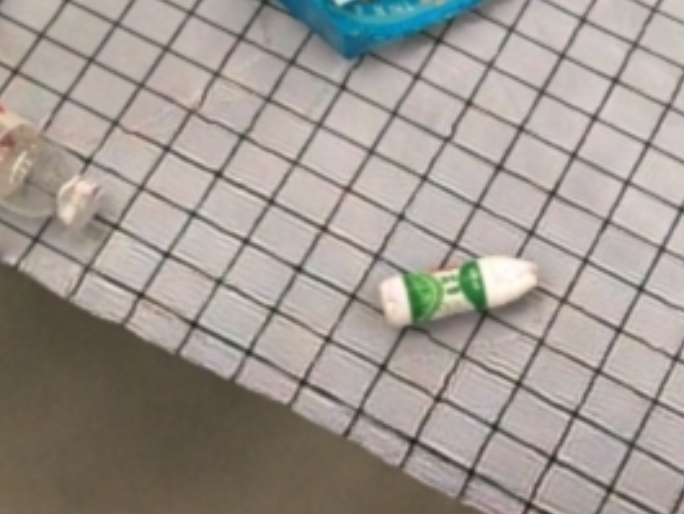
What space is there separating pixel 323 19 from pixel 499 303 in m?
0.26

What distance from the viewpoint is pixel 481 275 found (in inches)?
36.11

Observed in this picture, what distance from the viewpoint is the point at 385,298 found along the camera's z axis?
3.005 ft

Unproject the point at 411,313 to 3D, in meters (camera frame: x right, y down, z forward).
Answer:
(0.051, 0.042, 0.915)

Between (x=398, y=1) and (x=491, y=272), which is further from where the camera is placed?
(x=398, y=1)

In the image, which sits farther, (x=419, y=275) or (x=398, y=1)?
(x=398, y=1)

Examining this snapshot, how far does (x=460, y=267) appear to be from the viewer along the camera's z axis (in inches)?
36.45

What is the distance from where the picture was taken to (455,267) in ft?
3.04

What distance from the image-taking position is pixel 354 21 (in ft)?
3.26

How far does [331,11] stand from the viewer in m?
0.99

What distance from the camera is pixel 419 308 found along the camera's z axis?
3.000 feet

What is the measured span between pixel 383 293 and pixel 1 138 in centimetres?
30.2

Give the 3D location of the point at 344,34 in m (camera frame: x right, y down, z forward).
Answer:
(0.002, -0.171, 0.981)

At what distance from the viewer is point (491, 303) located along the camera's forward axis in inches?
36.35

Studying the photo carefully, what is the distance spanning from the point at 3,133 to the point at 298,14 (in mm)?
256

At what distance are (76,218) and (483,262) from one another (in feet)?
1.00
